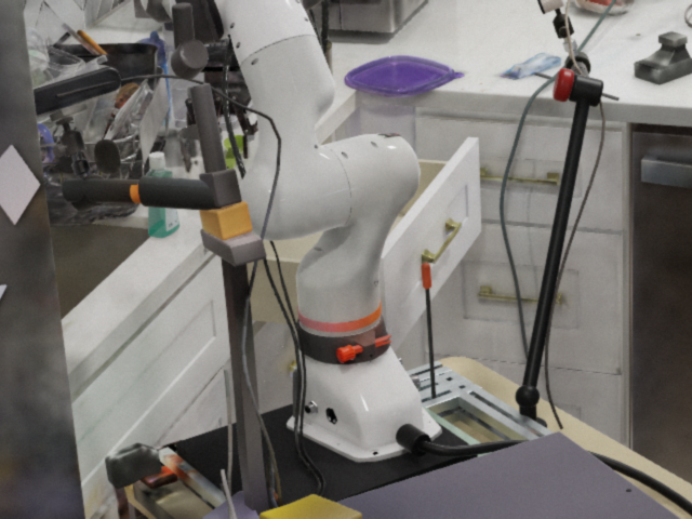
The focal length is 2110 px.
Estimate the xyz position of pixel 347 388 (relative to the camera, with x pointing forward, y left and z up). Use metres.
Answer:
(2.791, -0.002, -0.171)

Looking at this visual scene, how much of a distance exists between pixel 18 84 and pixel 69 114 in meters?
0.290

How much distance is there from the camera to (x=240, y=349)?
8.121ft

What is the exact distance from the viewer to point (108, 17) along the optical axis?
4178 mm

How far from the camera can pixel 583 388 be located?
385.2 cm

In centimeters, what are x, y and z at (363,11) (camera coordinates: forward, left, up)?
(391.2, -3.3, 46.0)

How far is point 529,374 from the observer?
2900mm

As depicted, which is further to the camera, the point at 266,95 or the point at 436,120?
the point at 436,120

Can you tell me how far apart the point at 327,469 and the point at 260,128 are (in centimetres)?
45.5

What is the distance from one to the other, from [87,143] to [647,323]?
44.38 inches

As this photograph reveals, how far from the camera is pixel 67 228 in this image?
3.299 metres

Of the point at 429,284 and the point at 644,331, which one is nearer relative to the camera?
the point at 429,284

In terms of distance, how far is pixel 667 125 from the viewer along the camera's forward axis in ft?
11.940

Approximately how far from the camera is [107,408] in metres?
2.916

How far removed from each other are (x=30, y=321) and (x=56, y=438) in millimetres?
156

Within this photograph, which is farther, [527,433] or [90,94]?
[527,433]

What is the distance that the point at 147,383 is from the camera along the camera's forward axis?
3.044m
